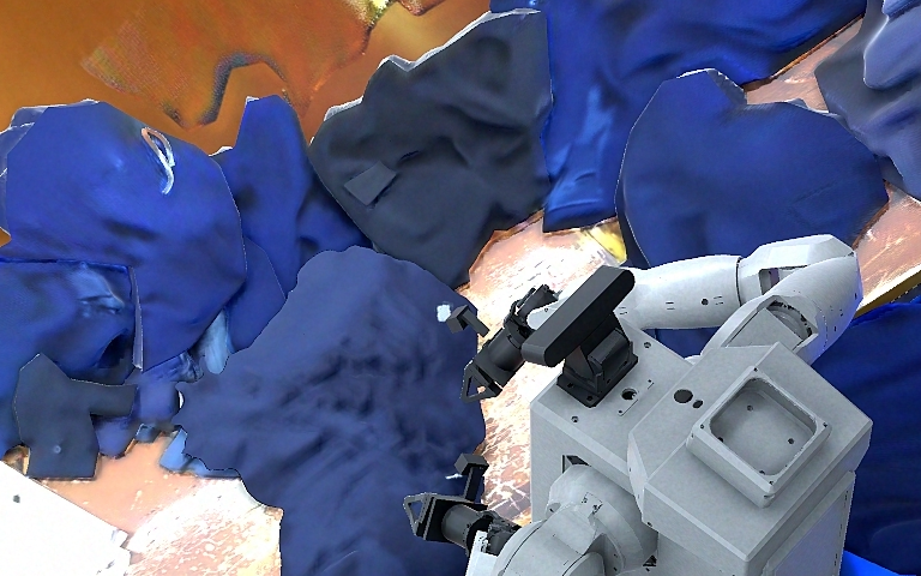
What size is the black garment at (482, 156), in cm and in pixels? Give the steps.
Physical size ≈ 38.2 cm
Edges: (389, 56), (535, 213)
Size in the image = √((535 − 389)² + (213 − 56)²) = 214 px
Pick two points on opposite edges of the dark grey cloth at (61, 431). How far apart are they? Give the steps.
Physical size ≈ 16.4 cm
Edges: (47, 477), (78, 380)
Size in the image = √((78 − 47)² + (477 − 380)²) = 102 px
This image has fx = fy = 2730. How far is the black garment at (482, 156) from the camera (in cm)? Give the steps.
Depth = focal length × physical size ÷ size in the image = 2730 × 38.2 ÷ 214 = 487.3 cm
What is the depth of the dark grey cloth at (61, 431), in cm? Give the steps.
Depth = focal length × physical size ÷ size in the image = 2730 × 16.4 ÷ 102 = 438.9 cm
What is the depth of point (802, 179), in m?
4.655
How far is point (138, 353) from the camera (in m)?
4.455
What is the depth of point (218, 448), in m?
4.396
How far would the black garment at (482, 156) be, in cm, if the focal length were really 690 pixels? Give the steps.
Depth = focal length × physical size ÷ size in the image = 690 × 38.2 ÷ 214 = 123.2 cm
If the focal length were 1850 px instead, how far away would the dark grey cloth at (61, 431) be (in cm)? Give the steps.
Depth = focal length × physical size ÷ size in the image = 1850 × 16.4 ÷ 102 = 297.5 cm
